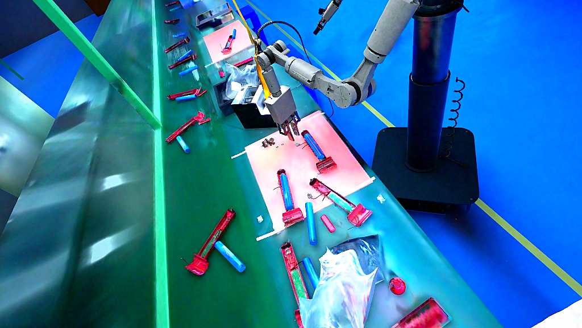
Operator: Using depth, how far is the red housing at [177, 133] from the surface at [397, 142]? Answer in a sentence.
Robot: The Euclidean distance from the red housing at [177, 133] to the surface at [397, 142] measures 50.8 in.
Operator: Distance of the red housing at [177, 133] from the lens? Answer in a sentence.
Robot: Measured from the camera, the red housing at [177, 133] is 56.4 in away.
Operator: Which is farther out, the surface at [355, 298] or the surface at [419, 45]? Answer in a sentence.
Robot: Ranking the surface at [355, 298] and the surface at [419, 45] by depth, the farther comes out as the surface at [419, 45].
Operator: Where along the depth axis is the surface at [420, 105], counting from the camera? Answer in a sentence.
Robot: From the viewpoint of this photo, the surface at [420, 105] is 45.6 in away.
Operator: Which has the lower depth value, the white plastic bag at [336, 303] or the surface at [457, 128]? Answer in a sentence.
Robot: Measured from the camera, the closer of the white plastic bag at [336, 303] and the surface at [457, 128] is the white plastic bag at [336, 303].
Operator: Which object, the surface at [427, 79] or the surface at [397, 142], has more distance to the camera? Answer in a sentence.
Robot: Between the surface at [427, 79] and the surface at [397, 142], the object deeper in the scene is the surface at [397, 142].
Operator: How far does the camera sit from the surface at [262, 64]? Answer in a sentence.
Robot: The surface at [262, 64] sits 32.5 in from the camera.
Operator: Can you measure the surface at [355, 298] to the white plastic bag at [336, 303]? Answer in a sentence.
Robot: The distance from the surface at [355, 298] to the white plastic bag at [336, 303] is 2.1 in.
